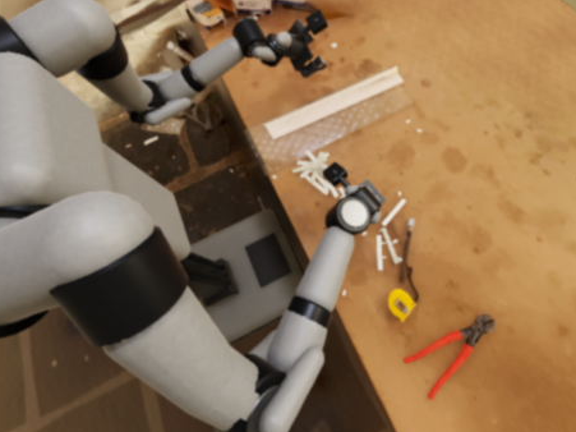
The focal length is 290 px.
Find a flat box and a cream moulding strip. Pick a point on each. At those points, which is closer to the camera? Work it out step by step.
Flat box: pixel (282, 0), depth ≈ 108.6 cm
Cream moulding strip: pixel (279, 131), depth ≈ 87.9 cm
Depths: 87.9 < 108.6
Answer: cream moulding strip
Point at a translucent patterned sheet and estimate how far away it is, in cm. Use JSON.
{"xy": [376, 105], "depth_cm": 90.3}
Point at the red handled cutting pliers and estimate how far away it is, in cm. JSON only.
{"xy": [487, 325], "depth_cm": 64.3}
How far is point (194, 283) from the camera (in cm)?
92.8
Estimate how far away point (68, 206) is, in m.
0.220
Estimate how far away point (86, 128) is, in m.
0.375
